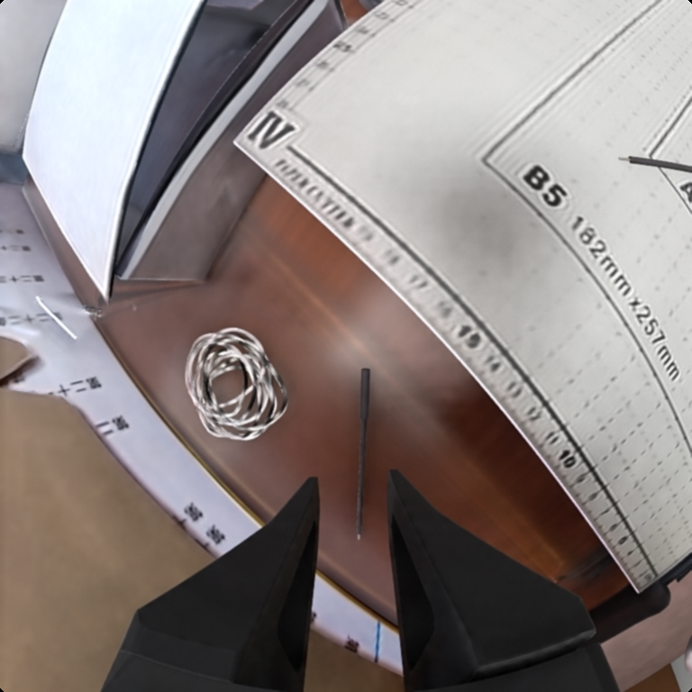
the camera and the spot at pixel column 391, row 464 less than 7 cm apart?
no
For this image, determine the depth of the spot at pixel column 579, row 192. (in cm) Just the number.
7.1
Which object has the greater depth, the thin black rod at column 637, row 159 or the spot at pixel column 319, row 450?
spot at pixel column 319, row 450
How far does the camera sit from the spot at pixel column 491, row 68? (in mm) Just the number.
71
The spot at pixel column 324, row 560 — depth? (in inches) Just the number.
6.5
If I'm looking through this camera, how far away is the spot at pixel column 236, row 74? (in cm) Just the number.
8.7
